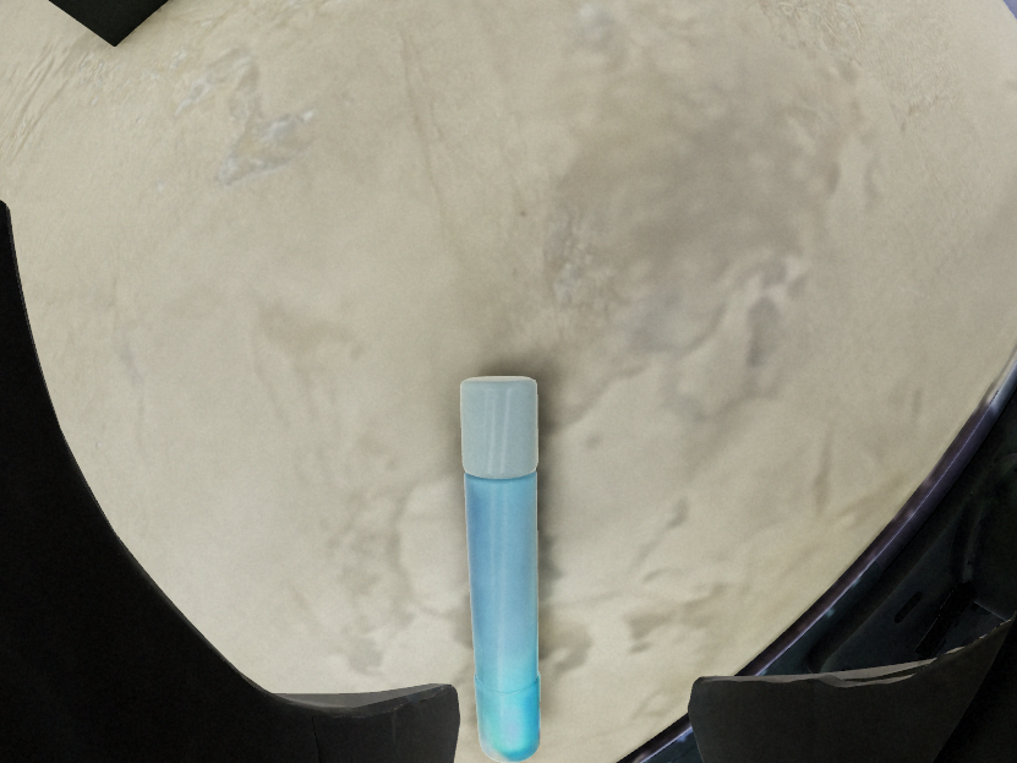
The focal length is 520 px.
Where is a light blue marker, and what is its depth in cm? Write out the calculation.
Pixel: (510, 528)
Opposite edges: (468, 570), (537, 568)
Apparent span = √((537 − 468)² + (570 − 568)²) = 69 px
True span ≈ 1.9 cm
Depth = focal length × true span ÷ apparent span = 520 × 1.9 ÷ 69 = 14.3 cm
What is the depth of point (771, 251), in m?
0.15
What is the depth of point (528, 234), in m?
0.14
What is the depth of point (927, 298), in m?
0.15
